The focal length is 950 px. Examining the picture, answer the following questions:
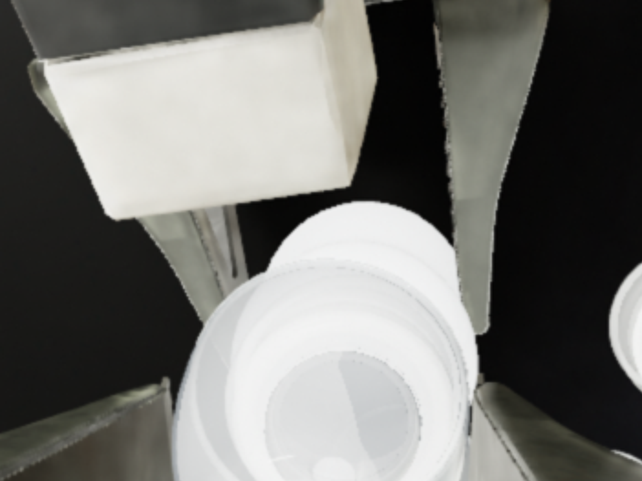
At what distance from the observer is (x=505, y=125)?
0.575ft

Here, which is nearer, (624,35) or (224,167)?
(224,167)

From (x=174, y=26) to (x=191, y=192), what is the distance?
0.065ft

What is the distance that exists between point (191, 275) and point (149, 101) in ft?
0.322

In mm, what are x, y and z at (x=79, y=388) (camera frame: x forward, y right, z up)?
(275, -68, -42)

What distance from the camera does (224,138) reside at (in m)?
0.103

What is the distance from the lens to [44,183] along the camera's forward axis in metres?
0.266

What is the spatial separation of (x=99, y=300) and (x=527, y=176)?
4.85 inches

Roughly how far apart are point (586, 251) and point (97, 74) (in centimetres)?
18.5

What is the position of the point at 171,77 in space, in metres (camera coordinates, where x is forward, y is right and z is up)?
(0.098, -0.015, 0.016)

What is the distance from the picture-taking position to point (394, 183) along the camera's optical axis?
0.843 ft

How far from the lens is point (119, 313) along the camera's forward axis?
27.0 cm

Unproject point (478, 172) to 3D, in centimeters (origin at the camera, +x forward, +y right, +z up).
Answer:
(18.1, 3.0, 1.3)

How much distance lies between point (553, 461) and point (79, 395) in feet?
0.686

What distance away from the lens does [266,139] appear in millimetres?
103

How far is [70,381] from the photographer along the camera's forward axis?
0.275m

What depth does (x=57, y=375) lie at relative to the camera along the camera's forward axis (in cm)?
27.5

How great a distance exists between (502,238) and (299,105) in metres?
0.166

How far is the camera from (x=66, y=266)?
269mm
